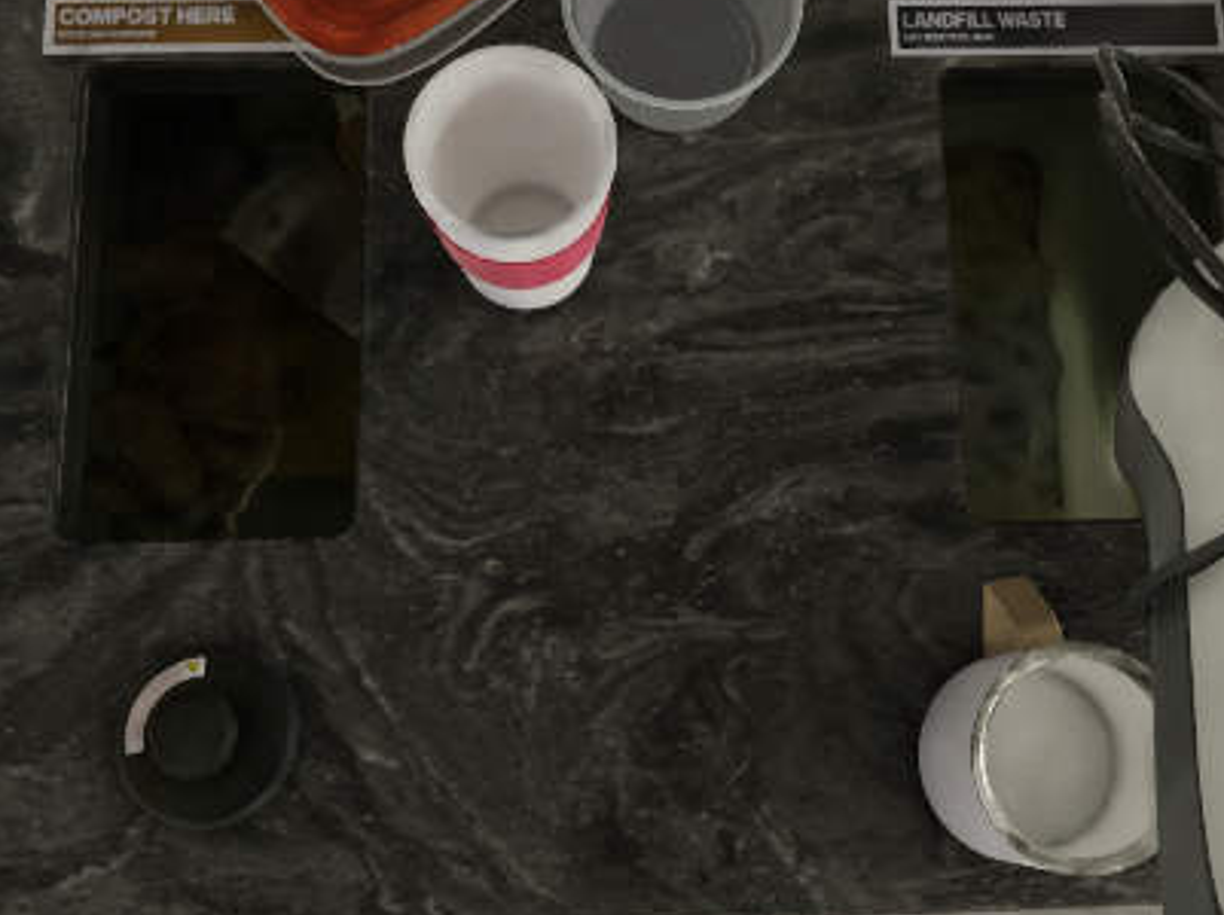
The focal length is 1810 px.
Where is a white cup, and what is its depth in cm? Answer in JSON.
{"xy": [511, 187], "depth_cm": 90.6}
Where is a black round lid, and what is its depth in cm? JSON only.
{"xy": [227, 721], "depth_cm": 79.5}
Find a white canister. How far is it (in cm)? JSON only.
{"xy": [1069, 727], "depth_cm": 83.6}
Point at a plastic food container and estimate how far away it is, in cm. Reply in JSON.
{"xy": [422, 50], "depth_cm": 88.9}
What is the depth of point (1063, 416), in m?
1.549
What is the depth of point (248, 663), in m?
0.828
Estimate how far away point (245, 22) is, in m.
0.930
